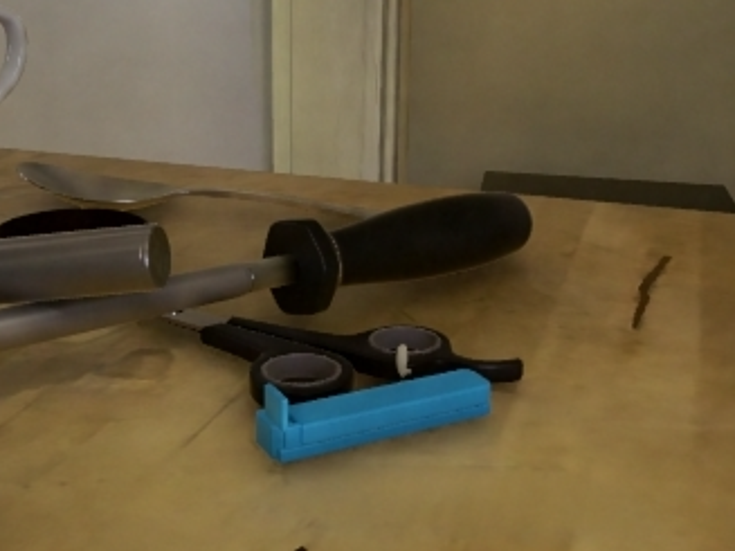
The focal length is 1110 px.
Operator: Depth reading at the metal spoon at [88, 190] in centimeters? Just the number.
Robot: 47.3
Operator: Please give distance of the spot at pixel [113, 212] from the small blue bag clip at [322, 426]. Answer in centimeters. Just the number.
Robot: 19.9
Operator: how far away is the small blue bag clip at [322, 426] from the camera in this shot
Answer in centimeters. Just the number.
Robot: 25.6
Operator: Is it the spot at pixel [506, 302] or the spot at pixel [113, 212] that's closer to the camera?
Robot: spot at pixel [506, 302]
